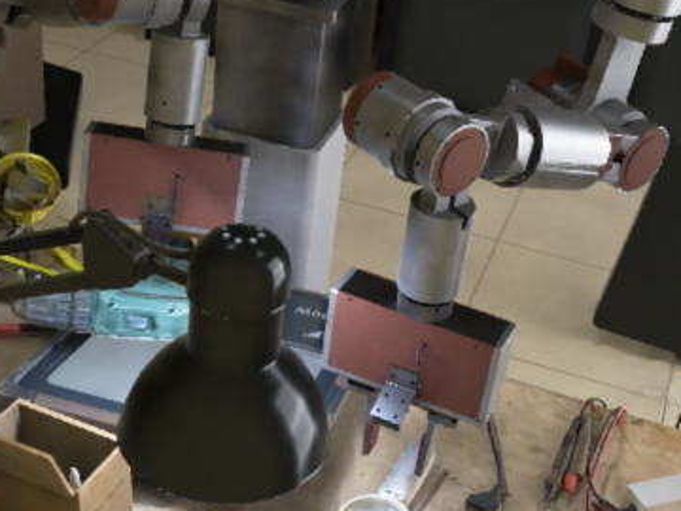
Depth estimate for pixel column 506, row 262, please. Answer: 2.8 m.
In terms of distance to the camera, which is greater: the black desk lamp seen at column 231, row 375 or pixel column 462, row 193? Answer: Pixel column 462, row 193.
What's the depth of pixel column 579, row 86 in this frame? Answer: 1.2 m.
Which lies at a shorter distance from the camera: pixel column 19, row 203 or pixel column 203, row 190? Answer: Pixel column 203, row 190.
